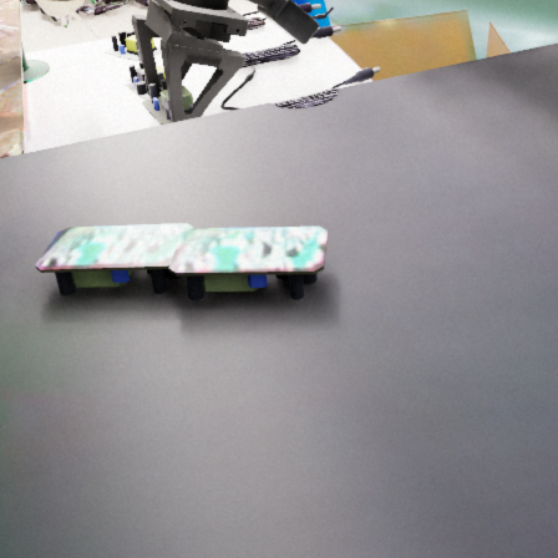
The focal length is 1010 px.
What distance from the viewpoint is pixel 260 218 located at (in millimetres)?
501

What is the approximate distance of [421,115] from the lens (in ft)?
1.930

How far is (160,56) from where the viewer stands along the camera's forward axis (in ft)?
3.459

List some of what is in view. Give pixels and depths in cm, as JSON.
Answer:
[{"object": "circuit board", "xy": [91, 262], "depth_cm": 44.5}]

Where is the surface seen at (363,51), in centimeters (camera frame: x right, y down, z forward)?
(18.6, -50.2, 220.6)

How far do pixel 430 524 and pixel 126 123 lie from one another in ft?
2.130

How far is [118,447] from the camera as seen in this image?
0.365 m

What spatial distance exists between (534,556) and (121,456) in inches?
5.68

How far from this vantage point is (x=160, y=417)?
0.376 meters

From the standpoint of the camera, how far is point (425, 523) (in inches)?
12.43

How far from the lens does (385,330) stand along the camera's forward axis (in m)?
0.406

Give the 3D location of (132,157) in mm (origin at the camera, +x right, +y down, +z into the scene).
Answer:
(-85, -71, 586)

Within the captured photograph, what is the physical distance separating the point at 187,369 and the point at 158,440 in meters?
0.042

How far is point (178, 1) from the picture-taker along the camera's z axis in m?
0.799

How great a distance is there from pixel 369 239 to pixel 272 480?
161mm
